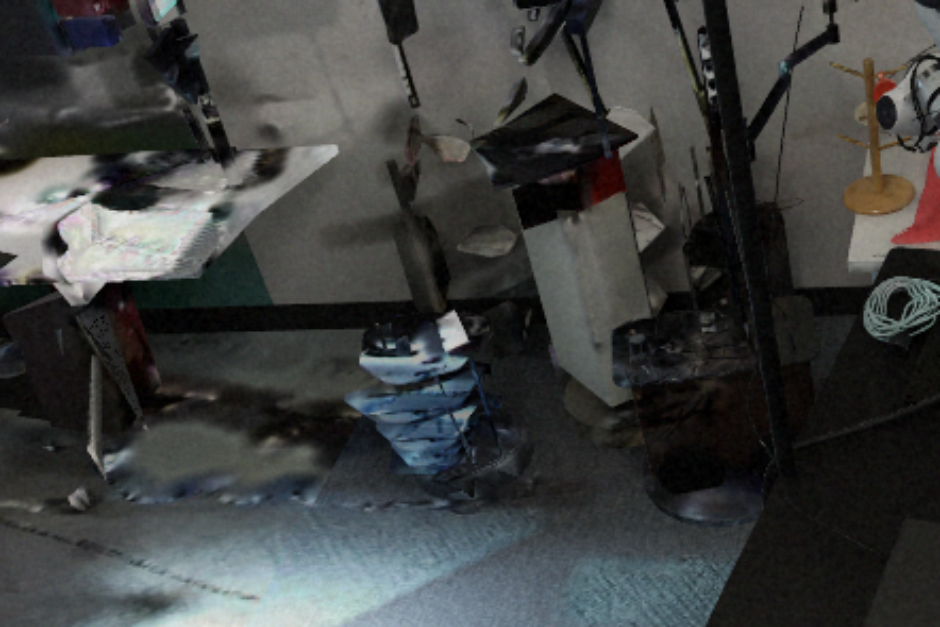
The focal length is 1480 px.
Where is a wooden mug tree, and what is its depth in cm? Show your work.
Position in the image: (860, 194)
Edges: (866, 57), (881, 214)
Span in pixels = √((881 − 866)² + (214 − 57)²) = 158 px
Real span ≈ 36.1 cm
Depth = focal length × real span ÷ span in pixels = 1480 × 36.1 ÷ 158 = 338.2 cm
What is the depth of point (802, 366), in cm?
356.7
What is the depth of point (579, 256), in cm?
360.1
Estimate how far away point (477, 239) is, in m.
4.17
